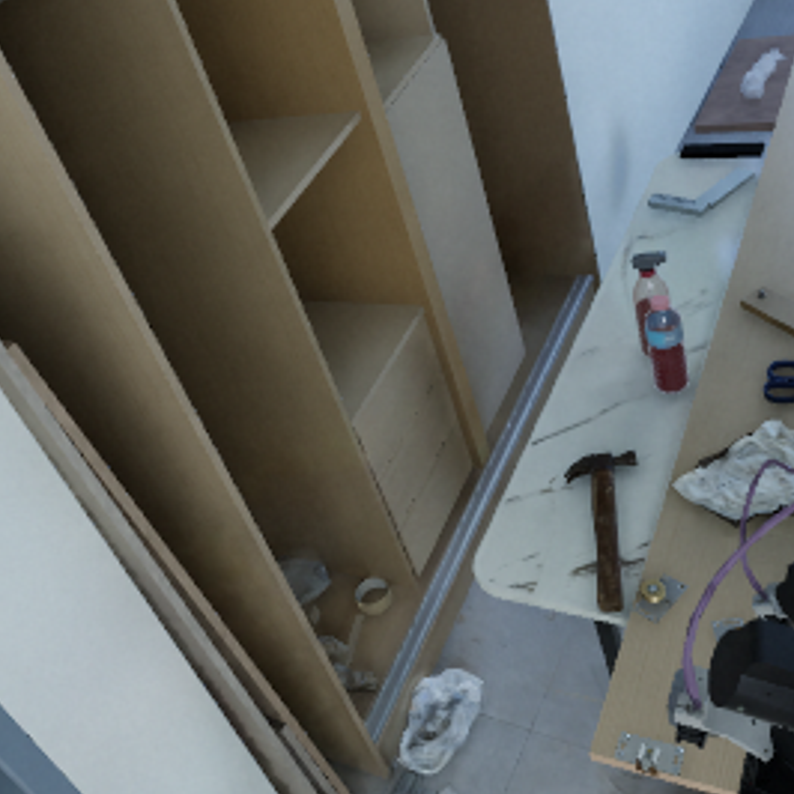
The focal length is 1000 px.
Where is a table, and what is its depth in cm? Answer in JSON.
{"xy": [526, 541], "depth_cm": 151.0}
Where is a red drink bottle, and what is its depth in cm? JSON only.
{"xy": [661, 326], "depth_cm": 154.6}
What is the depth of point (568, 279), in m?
2.992
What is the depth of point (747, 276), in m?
1.760
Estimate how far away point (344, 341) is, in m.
2.232
